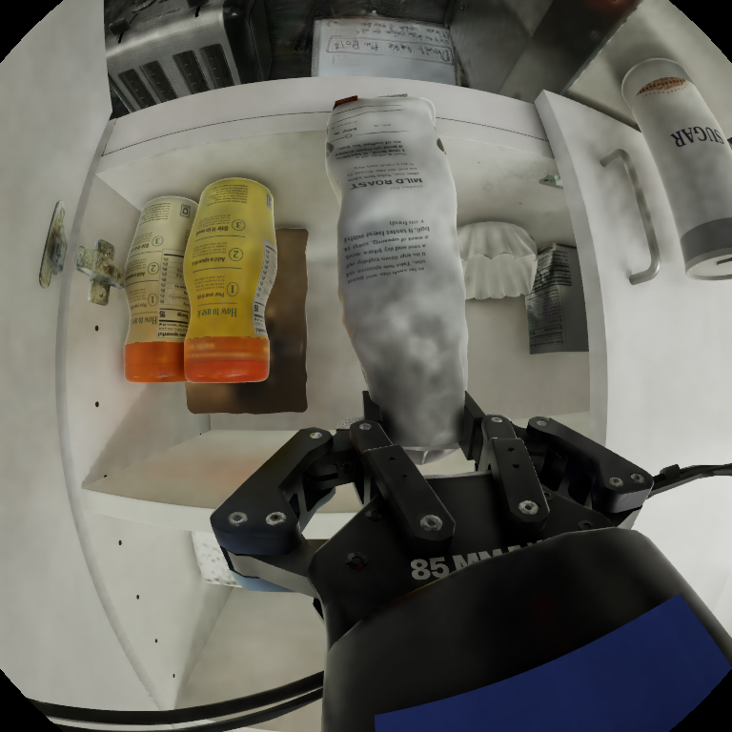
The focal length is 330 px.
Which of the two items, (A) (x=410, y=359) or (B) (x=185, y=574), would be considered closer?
(A) (x=410, y=359)

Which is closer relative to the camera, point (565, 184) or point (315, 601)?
point (315, 601)

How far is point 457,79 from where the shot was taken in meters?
0.436

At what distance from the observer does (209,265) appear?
22.1cm

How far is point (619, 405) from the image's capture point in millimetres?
174

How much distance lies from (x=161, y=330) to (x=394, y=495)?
250 millimetres

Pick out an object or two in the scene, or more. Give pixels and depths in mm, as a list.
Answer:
- coffee bag (400, 301): 149 mm
- sugar container (695, 228): 126 mm
- yellow canister (228, 269): 225 mm

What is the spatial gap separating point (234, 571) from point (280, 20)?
810 mm

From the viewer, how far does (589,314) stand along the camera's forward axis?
190mm

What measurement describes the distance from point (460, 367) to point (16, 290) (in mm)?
243

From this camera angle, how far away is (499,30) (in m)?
0.237

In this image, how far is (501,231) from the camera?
317 millimetres

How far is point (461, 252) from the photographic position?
30.7 cm

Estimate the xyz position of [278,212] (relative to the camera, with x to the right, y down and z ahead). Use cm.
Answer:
(-9.2, -16.2, 31.0)

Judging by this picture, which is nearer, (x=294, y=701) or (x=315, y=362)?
(x=294, y=701)

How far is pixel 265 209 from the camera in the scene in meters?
0.249

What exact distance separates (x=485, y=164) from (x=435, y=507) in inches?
10.45

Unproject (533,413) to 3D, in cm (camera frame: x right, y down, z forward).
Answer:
(28.2, 8.0, 49.9)
